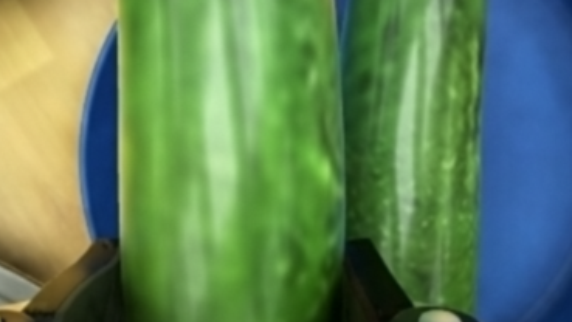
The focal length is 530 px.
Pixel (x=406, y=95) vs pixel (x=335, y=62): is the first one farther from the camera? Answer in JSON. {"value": true}
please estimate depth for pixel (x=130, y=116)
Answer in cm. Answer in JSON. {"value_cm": 8.5}
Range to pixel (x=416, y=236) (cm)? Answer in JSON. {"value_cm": 14.2}
